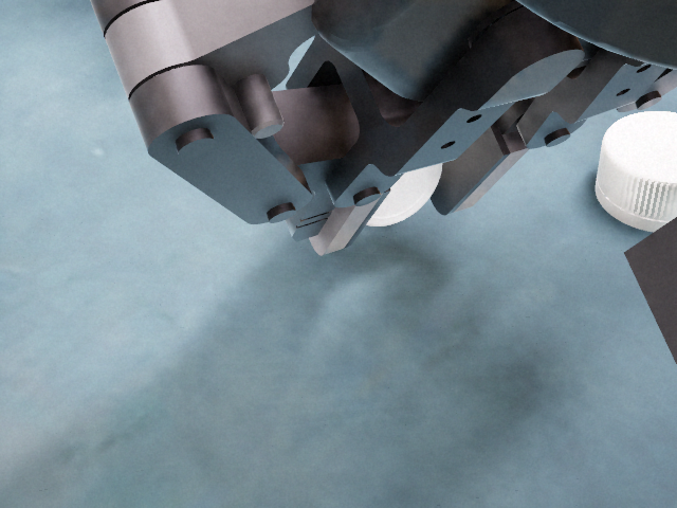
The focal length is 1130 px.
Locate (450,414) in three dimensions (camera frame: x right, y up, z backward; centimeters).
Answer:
(2.2, -3.2, -22.4)

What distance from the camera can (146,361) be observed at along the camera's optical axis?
237 millimetres

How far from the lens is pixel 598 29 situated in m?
0.116

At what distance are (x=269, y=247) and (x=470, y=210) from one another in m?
0.050

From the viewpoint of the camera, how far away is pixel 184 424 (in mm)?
224

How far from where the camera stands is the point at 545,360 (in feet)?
0.772

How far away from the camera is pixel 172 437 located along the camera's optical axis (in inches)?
8.71

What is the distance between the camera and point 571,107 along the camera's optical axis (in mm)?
191

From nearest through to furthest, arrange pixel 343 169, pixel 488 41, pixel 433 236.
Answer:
pixel 488 41 < pixel 343 169 < pixel 433 236

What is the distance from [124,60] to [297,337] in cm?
11.0

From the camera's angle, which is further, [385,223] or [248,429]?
[385,223]

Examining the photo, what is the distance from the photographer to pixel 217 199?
17.2cm

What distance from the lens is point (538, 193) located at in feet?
0.916

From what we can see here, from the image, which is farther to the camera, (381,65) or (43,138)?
(43,138)

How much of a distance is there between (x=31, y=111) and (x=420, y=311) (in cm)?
13.2

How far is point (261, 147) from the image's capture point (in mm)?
158

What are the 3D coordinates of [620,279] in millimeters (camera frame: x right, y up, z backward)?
(64, -6, -254)

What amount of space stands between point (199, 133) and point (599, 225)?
15.0 centimetres

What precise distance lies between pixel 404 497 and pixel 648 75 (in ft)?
0.287

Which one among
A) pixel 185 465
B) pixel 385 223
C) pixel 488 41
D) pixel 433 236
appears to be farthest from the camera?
pixel 433 236

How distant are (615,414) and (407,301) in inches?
2.05

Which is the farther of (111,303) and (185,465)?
(111,303)

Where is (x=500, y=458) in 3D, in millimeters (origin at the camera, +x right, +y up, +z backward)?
(31, -39, -216)
